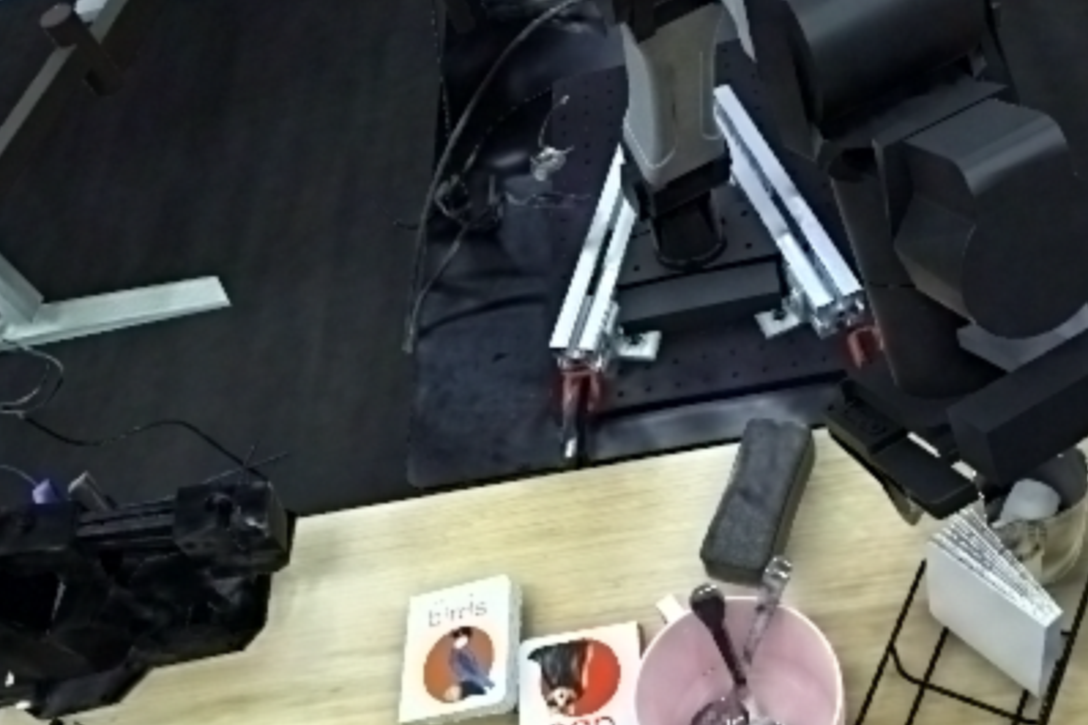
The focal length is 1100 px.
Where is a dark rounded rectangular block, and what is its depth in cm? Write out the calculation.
Location: (769, 510)
Opposite edges: (730, 582), (790, 421)
Apparent span = √((790 - 730)² + (582 - 421)²) = 172 px
Physical span ≈ 13.0 cm
Distance from the camera = focal length · physical span / apparent span = 1100 · 13.0 / 172 = 83.1 cm
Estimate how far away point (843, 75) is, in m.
0.391
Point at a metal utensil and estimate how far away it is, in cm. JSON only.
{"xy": [712, 600], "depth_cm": 68.0}
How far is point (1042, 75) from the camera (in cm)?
203.6
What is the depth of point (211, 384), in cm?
215.6
